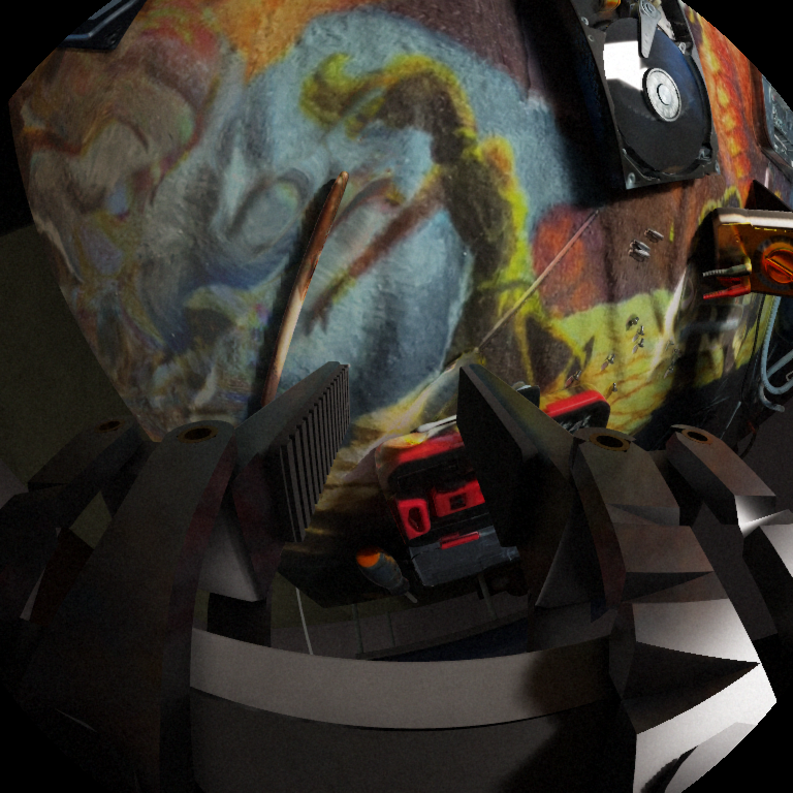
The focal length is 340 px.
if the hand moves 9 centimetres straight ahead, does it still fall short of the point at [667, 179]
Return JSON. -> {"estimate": false}
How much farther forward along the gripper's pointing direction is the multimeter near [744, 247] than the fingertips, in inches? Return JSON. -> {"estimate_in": 1.7}
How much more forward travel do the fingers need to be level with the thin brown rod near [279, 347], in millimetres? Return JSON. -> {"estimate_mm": 42}
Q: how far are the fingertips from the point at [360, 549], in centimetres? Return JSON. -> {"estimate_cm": 20.2}
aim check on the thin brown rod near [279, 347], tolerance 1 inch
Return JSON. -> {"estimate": false}
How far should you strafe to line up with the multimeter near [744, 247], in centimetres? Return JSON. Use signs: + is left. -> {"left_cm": -23.2}
